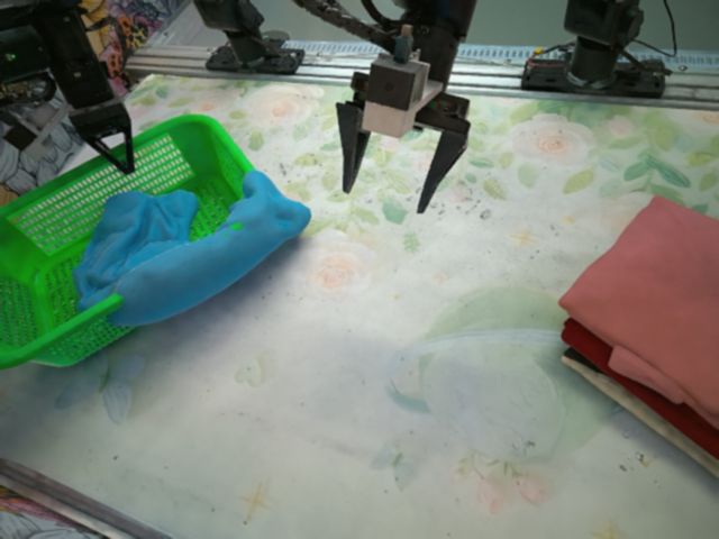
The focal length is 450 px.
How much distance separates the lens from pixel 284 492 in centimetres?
44.7

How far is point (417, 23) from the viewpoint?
1.198 feet

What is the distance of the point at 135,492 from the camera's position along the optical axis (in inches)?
18.57

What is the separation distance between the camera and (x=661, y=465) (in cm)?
40.7

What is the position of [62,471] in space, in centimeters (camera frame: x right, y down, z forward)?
(-33.2, 22.5, 49.8)

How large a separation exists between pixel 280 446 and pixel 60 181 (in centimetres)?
47.6

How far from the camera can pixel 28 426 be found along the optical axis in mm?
534

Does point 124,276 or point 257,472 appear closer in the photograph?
point 257,472

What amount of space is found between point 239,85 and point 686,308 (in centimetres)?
78.8

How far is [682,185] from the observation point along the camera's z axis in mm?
566

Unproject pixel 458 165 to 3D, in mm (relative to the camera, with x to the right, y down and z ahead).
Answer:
(144, -151, 646)

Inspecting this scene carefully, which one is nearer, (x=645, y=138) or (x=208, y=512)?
(x=208, y=512)

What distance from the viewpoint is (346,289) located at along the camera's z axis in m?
0.564

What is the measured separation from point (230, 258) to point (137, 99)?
22.44 inches

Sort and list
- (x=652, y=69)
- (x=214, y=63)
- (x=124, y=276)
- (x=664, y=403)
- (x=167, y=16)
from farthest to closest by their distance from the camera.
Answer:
(x=167, y=16), (x=214, y=63), (x=652, y=69), (x=124, y=276), (x=664, y=403)

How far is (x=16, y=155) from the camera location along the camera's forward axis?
0.798 metres

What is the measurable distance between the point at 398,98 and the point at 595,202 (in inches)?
15.43
